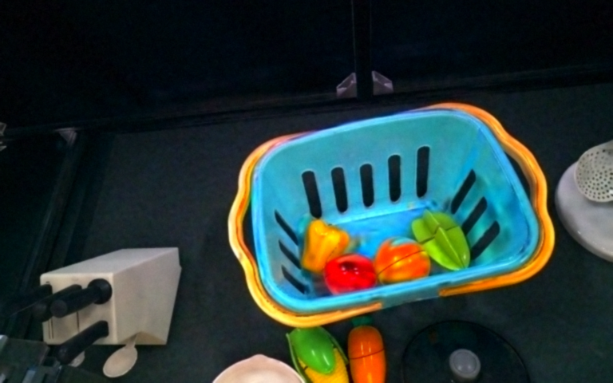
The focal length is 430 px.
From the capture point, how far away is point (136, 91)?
0.61 meters

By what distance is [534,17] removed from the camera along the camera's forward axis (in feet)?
1.70

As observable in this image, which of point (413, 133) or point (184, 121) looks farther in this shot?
point (184, 121)

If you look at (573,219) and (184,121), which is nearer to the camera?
(573,219)

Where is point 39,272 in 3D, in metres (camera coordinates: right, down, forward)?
(-0.332, 0.101, 0.534)

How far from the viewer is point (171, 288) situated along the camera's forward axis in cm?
48.8

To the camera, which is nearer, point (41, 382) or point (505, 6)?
point (41, 382)

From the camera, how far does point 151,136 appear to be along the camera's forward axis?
646 millimetres

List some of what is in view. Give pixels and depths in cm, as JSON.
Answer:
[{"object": "toy knife", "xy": [71, 351], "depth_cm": 33.3}, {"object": "yellow orange toy food", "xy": [317, 249], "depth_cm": 46.8}, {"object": "toy skimmer", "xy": [583, 174], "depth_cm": 46.7}, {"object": "toy spoon", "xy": [127, 361], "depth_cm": 40.0}, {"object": "green toy", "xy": [440, 249], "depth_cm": 45.7}, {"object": "teal basket", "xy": [266, 179], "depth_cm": 43.5}]

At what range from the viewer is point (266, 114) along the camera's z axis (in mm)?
630

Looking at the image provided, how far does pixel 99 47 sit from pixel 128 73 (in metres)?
0.05

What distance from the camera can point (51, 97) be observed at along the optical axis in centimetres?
62.1

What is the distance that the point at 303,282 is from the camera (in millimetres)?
479

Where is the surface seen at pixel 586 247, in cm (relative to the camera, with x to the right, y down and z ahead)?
(30.4, 6.1, 46.6)

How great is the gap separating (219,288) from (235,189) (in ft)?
0.45

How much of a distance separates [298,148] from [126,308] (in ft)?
0.74

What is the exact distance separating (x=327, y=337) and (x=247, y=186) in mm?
168

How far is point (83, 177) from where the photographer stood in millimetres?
624
